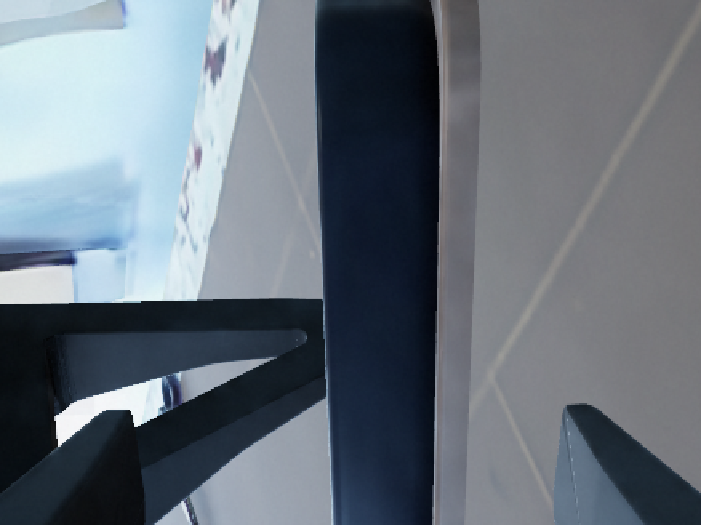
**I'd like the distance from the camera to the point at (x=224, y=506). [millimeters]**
approx. 1152 millimeters

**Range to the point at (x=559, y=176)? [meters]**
approx. 0.522 meters

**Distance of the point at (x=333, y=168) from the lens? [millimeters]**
approx. 102 millimeters

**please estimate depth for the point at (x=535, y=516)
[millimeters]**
approx. 575 millimeters

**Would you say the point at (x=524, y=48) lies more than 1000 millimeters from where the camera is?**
no

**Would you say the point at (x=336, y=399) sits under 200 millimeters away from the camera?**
yes

